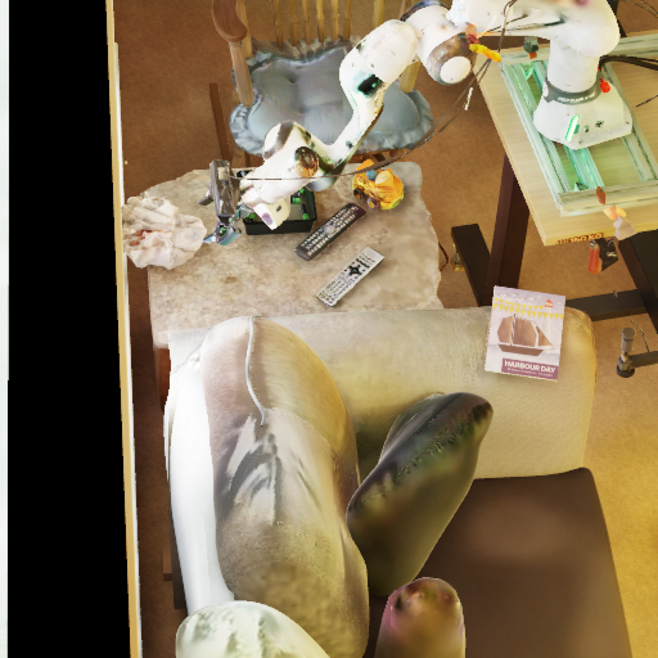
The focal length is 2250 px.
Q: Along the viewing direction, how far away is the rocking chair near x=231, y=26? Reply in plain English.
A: The rocking chair near x=231, y=26 sits 17.7 feet from the camera.
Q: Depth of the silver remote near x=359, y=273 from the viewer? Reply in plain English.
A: The depth at the silver remote near x=359, y=273 is 16.5 feet.
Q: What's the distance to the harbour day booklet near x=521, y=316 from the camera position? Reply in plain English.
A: Measured from the camera, the harbour day booklet near x=521, y=316 is 15.7 feet away.
